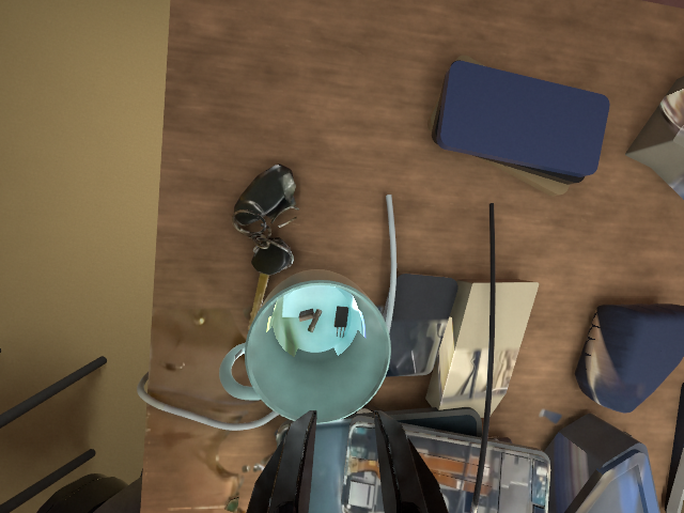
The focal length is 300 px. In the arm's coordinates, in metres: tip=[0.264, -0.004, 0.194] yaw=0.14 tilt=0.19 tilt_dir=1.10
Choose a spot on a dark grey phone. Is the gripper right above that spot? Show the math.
Dark grey phone: pixel (430, 315)
Where the gripper would land: (328, 337)
Offset right in the image ≈ 0.088 m
Offset up in the image ≈ 0.018 m
Image right, in the arm's axes = (cos(yaw), sin(yaw)) = (cos(0.14), sin(0.14)) = (0.990, 0.140)
Image up, in the arm's axes = (-sin(yaw), cos(yaw)) = (-0.140, 0.990)
Move = offset right × image right + offset up × image up = 0.088 × (0.990, 0.140) + 0.018 × (-0.140, 0.990) = (0.085, 0.030) m
Target = tip + move = (0.264, -0.004) + (0.085, 0.030) = (0.349, 0.026) m
Distance to move = √(0.085² + 0.030²) = 0.090 m
Lined up (within 0.02 m)? 0.090 ≥ 0.02, so no
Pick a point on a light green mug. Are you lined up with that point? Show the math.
Light green mug: pixel (352, 366)
Where the gripper would land: (328, 337)
Offset right in the image ≈ 0.015 m
Offset up in the image ≈ -0.012 m
Image right, in the arm's axes = (cos(yaw), sin(yaw)) = (cos(0.14), sin(0.14)) = (0.990, 0.140)
Image up, in the arm's axes = (-sin(yaw), cos(yaw)) = (-0.140, 0.990)
Move = offset right × image right + offset up × image up = 0.015 × (0.990, 0.140) + (-0.012) × (-0.140, 0.990) = (0.017, -0.010) m
Target = tip + move = (0.264, -0.004) + (0.017, -0.010) = (0.281, -0.014) m
Distance to move = √(0.017² + (-0.010)²) = 0.01972 m
Lined up (within 0.02 m)? 0.01972 < 0.02, so yes
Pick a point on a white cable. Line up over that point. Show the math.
White cable: pixel (152, 403)
Where the gripper would land: (328, 337)
Offset right in the image ≈ -0.141 m
Offset up in the image ≈ -0.049 m
Image right, in the arm's axes = (cos(yaw), sin(yaw)) = (cos(0.14), sin(0.14)) = (0.990, 0.140)
Image up, in the arm's axes = (-sin(yaw), cos(yaw)) = (-0.140, 0.990)
Move = offset right × image right + offset up × image up = -0.141 × (0.990, 0.140) + (-0.049) × (-0.140, 0.990) = (-0.133, -0.068) m
Target = tip + move = (0.264, -0.004) + (-0.133, -0.068) = (0.131, -0.072) m
Distance to move = √((-0.133)² + (-0.068)²) = 0.149 m
Lined up already (within 0.02 m)? 0.149 ≥ 0.02, so no
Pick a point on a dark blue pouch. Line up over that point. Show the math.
Dark blue pouch: pixel (632, 339)
Where the gripper would land: (328, 337)
Offset right in the image ≈ 0.251 m
Offset up in the image ≈ 0.001 m
Image right, in the arm's axes = (cos(yaw), sin(yaw)) = (cos(0.14), sin(0.14)) = (0.990, 0.140)
Image up, in the arm's axes = (-sin(yaw), cos(yaw)) = (-0.140, 0.990)
Move = offset right × image right + offset up × image up = 0.251 × (0.990, 0.140) + 0.001 × (-0.140, 0.990) = (0.248, 0.036) m
Target = tip + move = (0.264, -0.004) + (0.248, 0.036) = (0.512, 0.032) m
Distance to move = √(0.248² + 0.036²) = 0.251 m
Lined up already (within 0.02 m)? 0.251 ≥ 0.02, so no
